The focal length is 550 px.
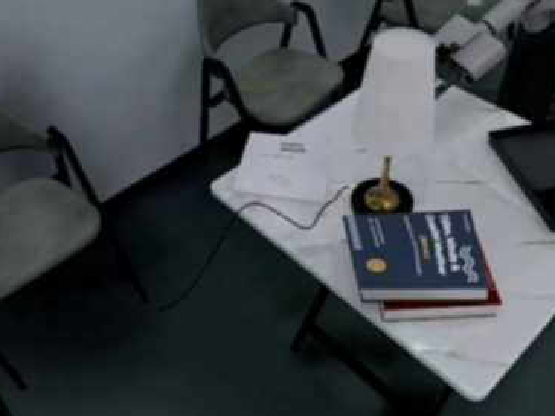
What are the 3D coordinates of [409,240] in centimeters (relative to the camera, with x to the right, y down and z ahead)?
(24.3, 6.0, 101.9)

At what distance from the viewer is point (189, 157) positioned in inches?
93.79

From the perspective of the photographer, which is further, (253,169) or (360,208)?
(253,169)

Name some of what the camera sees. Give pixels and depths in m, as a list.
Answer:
- table lamp (404, 110): 0.934 m
- white thin book (307, 179): 1.249 m
- thick blue book (450, 247): 1.002 m
- red book (420, 307): 0.966 m

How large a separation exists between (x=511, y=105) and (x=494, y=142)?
2.147 feet

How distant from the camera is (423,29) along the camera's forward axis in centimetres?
233.2

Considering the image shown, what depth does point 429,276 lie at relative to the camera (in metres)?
0.956

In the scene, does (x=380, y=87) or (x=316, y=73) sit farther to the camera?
(x=316, y=73)

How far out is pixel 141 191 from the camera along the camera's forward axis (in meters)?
2.283

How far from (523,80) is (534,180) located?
2.284ft

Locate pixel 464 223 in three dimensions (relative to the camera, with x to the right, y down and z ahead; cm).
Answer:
(35.2, 3.0, 104.4)

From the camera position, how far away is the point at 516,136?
4.284ft

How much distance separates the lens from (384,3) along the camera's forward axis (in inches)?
96.30

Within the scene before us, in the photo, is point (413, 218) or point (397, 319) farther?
point (413, 218)

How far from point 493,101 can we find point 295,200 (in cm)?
129.7

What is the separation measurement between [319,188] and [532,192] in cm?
44.5

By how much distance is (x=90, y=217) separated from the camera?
5.356ft

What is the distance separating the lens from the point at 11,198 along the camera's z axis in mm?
1700
